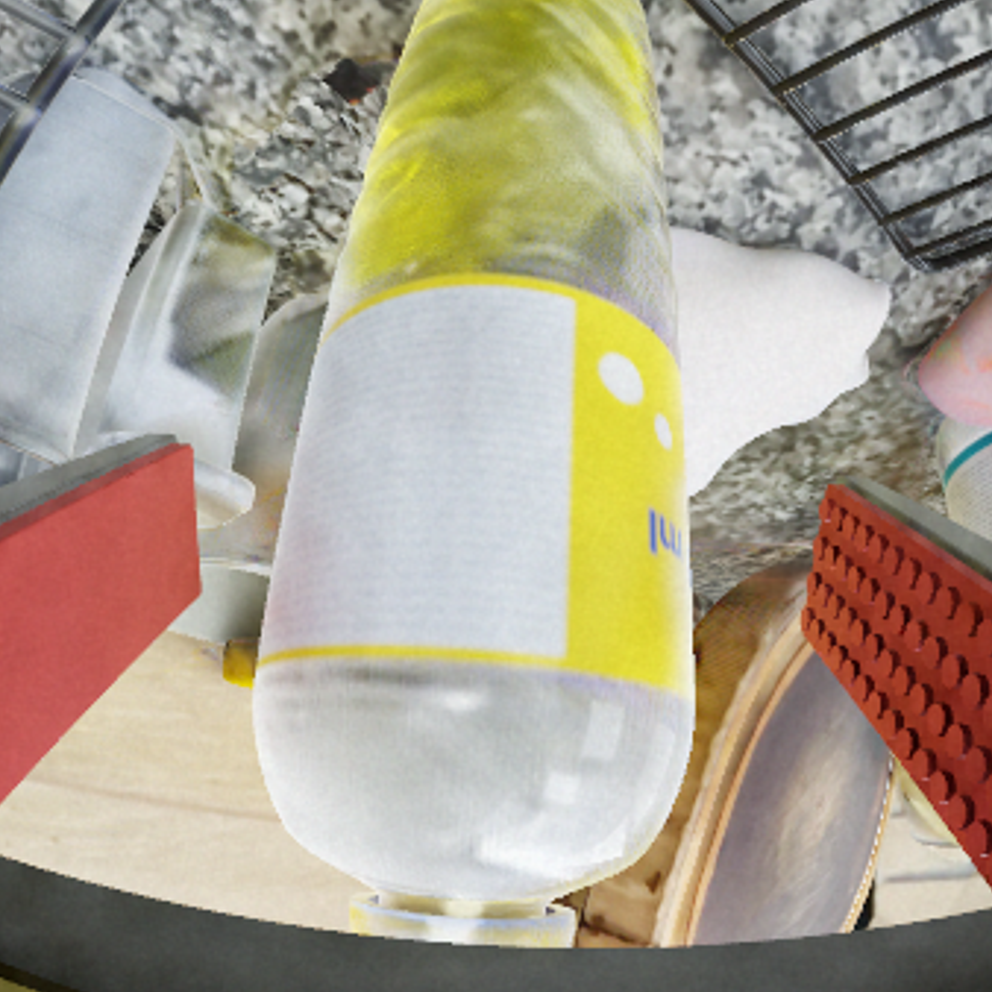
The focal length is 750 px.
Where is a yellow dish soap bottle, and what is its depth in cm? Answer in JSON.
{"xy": [518, 485], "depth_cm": 8.1}
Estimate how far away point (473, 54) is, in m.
0.118
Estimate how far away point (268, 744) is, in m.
0.079
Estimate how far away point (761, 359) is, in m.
0.217
